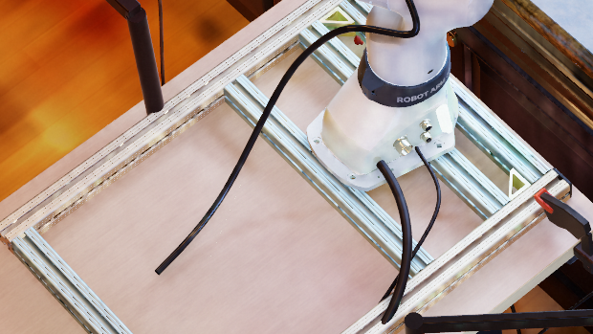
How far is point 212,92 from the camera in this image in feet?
13.171

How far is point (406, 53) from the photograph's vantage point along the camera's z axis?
375.3cm

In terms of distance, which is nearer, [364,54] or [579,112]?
[364,54]

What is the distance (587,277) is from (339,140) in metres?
0.754

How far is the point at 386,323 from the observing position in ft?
12.437

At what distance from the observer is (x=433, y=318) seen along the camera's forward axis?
12.090 feet

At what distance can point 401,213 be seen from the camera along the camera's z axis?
12.574 ft

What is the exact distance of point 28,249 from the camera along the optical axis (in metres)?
3.893

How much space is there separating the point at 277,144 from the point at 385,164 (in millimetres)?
183

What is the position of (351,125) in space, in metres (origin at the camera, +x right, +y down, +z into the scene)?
(0.077, -0.058, 3.874)

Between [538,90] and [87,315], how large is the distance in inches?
31.84

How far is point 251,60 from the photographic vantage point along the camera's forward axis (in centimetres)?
404.0

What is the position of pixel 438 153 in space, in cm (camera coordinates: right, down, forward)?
(20.1, -1.9, 391.9)

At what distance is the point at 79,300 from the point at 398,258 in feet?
1.459

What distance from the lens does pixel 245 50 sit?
13.290ft

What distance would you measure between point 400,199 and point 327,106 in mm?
178

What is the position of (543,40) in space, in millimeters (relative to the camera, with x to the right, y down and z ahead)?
(363, -185, 4051)

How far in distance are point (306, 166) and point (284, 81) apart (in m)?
0.184

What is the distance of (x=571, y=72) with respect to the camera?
404.1 centimetres
